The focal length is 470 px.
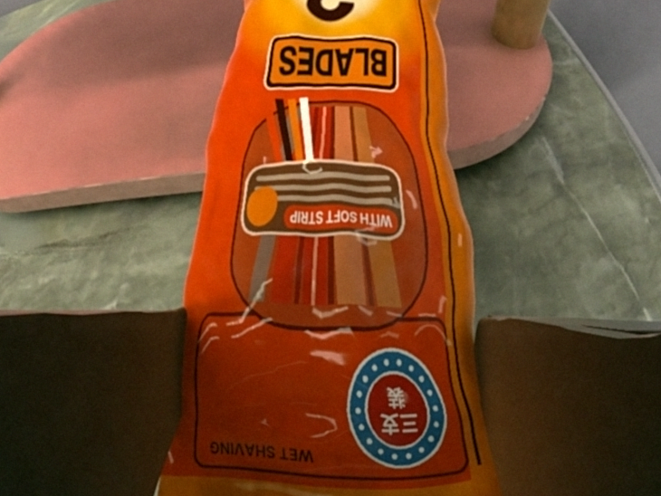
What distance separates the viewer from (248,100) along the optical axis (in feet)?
0.36

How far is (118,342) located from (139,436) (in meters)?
0.02

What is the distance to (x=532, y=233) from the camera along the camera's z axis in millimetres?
215

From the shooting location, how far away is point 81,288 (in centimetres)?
22.1

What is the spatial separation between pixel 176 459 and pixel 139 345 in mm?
32

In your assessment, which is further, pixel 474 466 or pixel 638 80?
pixel 638 80

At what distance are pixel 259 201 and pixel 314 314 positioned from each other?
2.7 cm

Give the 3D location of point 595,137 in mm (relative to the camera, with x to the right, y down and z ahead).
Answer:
(153, -65, 240)

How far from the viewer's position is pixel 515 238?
21.4cm

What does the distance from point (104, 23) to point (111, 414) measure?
0.32m

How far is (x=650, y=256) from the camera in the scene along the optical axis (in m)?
0.20

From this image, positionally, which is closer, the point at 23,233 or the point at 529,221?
the point at 529,221

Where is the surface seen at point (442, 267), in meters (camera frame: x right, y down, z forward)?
(0.023, 0.004, 0.094)

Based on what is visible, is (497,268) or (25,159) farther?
(25,159)

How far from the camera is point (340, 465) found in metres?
0.09

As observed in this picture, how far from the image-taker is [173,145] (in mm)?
225

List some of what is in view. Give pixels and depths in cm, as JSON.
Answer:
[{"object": "orange razor pack", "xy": [354, 73], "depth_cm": 11.2}]

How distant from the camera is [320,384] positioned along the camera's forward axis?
3.48 inches
